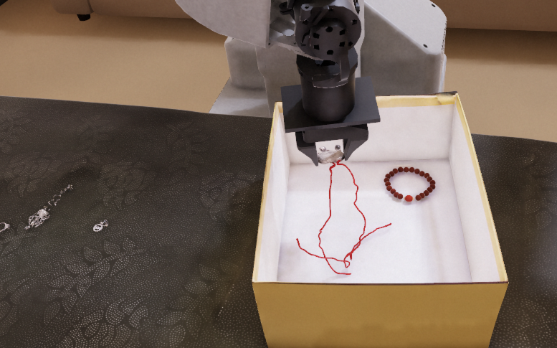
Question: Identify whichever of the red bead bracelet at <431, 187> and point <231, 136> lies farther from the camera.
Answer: point <231, 136>

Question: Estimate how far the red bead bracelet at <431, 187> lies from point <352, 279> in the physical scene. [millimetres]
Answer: 182 millimetres

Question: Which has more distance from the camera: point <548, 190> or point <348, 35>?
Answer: point <548, 190>

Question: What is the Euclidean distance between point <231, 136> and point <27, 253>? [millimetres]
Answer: 345 millimetres

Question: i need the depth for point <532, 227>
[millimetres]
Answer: 769 millimetres

